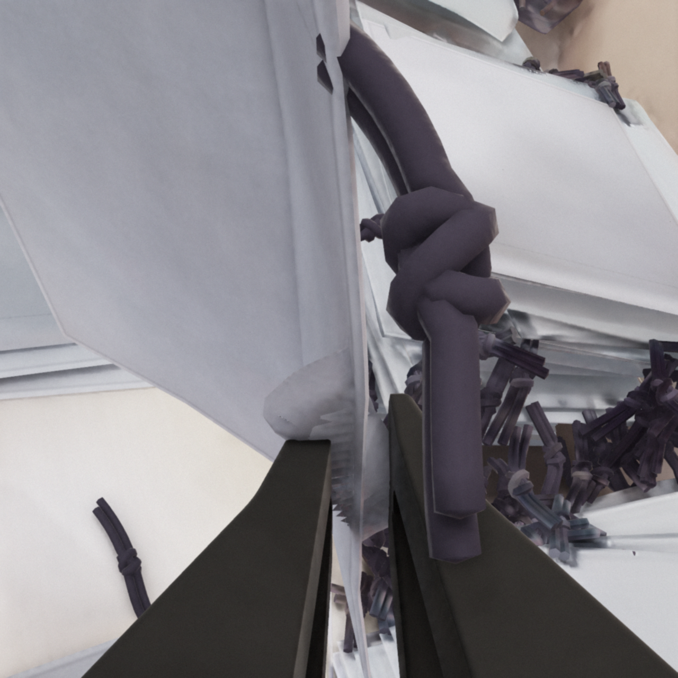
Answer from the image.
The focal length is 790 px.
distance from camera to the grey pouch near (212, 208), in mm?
Somewhere near 157 mm.
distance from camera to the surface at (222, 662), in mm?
Somewhere near 62 mm.
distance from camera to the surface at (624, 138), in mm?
Somewhere near 432 mm.
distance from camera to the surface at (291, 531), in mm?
Somewhere near 81 mm.
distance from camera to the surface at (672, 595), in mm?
Somewhere near 307 mm.
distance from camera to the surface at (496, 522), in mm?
Somewhere near 83 mm.
